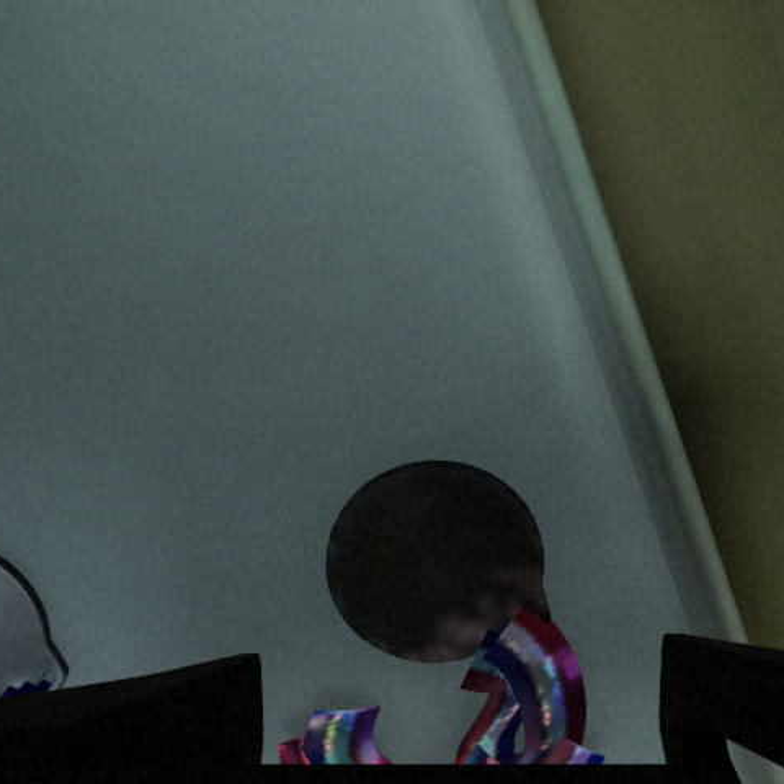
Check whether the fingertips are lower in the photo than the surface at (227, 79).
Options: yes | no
yes
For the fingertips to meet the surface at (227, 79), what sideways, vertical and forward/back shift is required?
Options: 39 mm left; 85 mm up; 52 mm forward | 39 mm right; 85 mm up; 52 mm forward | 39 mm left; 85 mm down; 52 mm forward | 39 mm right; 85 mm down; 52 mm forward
39 mm left; 85 mm up; 52 mm forward
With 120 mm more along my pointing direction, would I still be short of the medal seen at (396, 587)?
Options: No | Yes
No
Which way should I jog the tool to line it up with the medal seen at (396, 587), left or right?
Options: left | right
left
